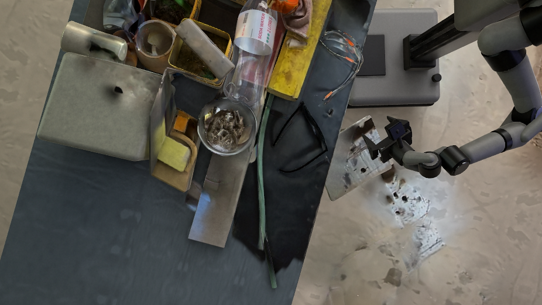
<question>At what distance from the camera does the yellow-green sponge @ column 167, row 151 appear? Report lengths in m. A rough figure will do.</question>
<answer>1.1</answer>
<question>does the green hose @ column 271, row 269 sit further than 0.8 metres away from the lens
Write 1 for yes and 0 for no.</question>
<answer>1</answer>
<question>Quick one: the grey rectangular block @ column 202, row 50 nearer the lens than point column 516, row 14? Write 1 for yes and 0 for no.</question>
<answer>1</answer>
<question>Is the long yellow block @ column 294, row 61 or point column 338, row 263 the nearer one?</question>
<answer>long yellow block @ column 294, row 61</answer>
